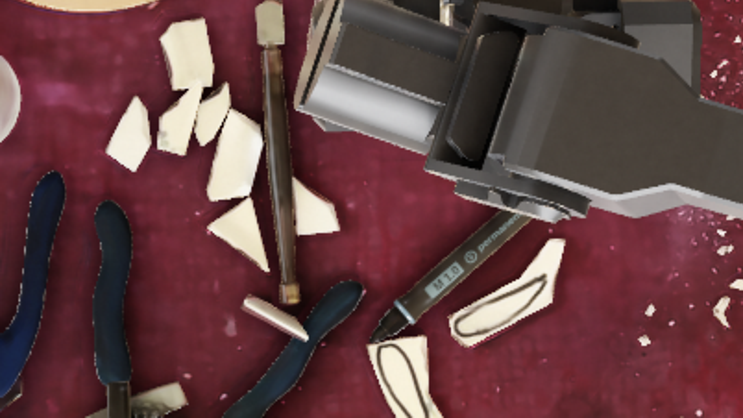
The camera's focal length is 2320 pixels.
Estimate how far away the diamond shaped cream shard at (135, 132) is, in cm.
122.1
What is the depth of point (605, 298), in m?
1.231
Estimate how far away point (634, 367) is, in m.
1.225
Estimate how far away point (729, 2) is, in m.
1.263
